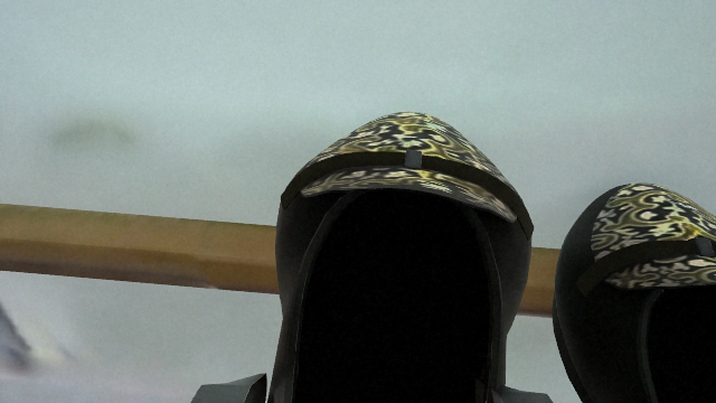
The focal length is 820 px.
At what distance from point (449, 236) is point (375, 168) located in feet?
0.208

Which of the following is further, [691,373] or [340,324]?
[691,373]

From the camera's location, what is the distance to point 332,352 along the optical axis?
0.262 meters

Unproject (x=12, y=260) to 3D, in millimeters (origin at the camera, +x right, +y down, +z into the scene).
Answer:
(-163, 28, 388)

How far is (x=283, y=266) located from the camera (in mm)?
254

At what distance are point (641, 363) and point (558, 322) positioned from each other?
0.230ft

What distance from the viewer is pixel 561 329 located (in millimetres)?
330

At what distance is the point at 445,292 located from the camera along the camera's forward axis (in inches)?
11.32

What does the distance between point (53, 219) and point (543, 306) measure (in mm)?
233

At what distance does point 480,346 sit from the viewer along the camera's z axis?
268mm

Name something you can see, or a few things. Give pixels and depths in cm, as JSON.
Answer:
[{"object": "wooden shoe shelf", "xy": [35, 245], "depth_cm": 38.1}]

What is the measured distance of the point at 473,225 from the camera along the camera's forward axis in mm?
249

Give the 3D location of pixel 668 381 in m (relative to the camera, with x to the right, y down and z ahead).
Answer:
(0.116, 0.067, 0.308)

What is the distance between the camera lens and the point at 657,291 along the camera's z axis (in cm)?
28.1

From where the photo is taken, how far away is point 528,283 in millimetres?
367

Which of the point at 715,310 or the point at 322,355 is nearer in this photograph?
the point at 322,355

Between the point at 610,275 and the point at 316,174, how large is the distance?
0.372 feet

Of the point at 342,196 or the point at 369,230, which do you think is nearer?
the point at 342,196
